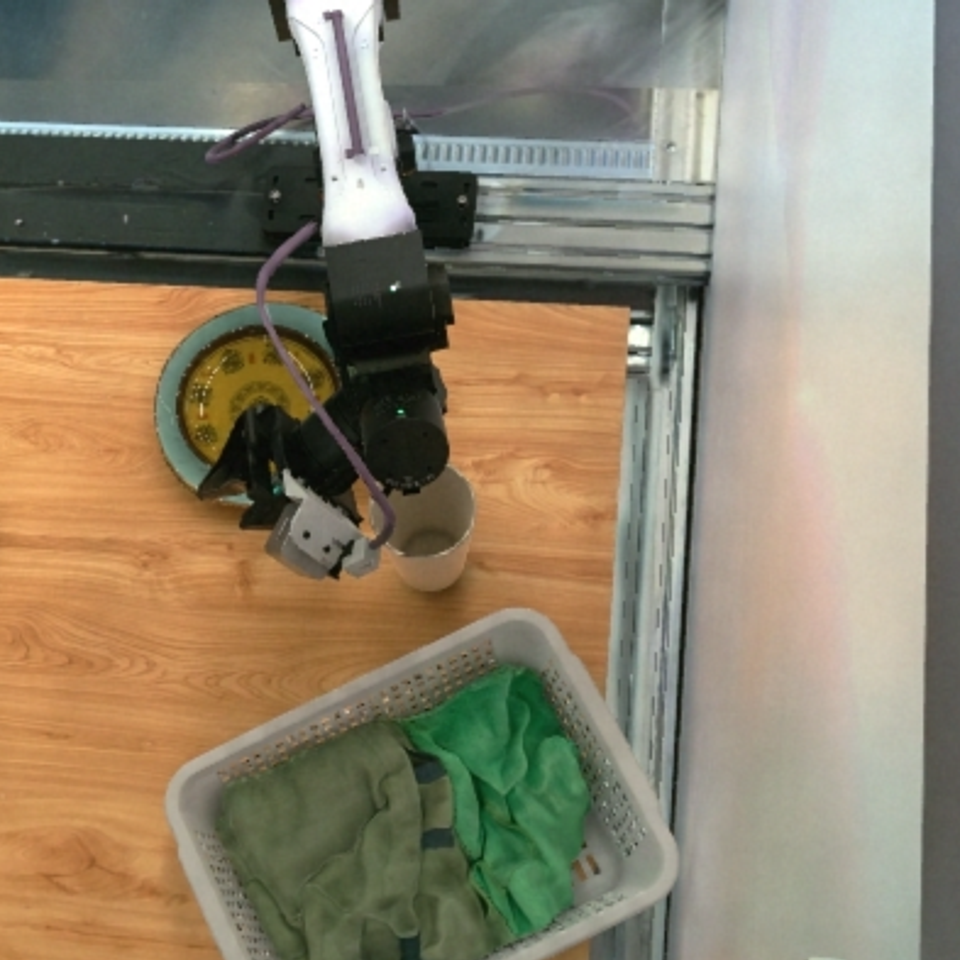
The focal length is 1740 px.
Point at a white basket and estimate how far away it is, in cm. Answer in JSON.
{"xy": [536, 636], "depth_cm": 140.8}
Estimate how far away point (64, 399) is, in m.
1.63
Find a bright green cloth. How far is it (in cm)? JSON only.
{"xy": [543, 819], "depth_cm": 141.0}
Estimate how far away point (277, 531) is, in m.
1.20
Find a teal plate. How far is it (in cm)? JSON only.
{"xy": [238, 316], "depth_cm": 159.8}
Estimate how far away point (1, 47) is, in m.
1.76
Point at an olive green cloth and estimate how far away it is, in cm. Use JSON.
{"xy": [343, 927], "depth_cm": 139.0}
